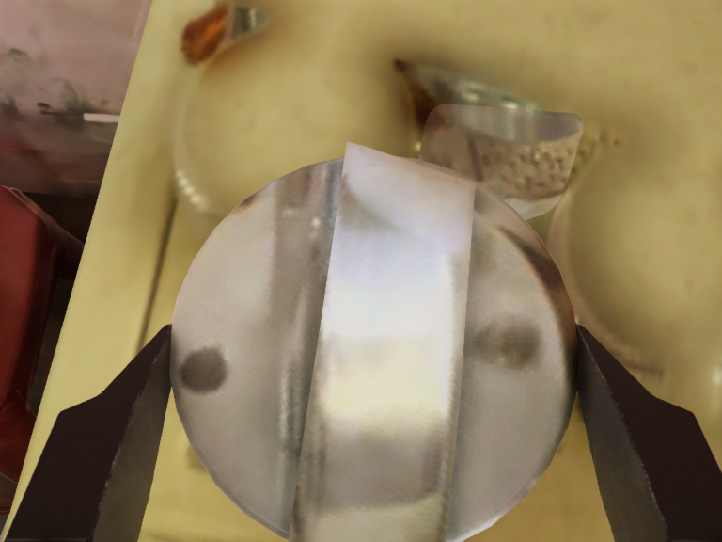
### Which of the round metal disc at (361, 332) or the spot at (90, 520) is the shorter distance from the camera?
The spot at (90, 520)

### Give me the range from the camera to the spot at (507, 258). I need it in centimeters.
17 cm

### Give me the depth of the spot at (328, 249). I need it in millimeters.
171 mm

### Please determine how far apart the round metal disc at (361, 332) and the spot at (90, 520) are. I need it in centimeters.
6 cm

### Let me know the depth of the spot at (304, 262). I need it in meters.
0.17 m

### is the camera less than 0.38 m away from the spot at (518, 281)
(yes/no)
Yes

